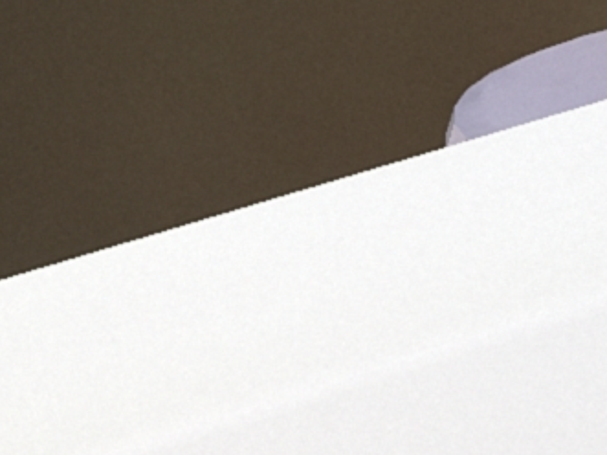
**camera to the spot at <142, 55> distance pls
Measure in metres. Digits only.**
2.75

**Is distance camera to the spot at <259, 63> smaller than 1 meter? (Y/N)**
N.

**distance from camera to the spot at <351, 61>? Measure in metres. Digits only.**
2.65

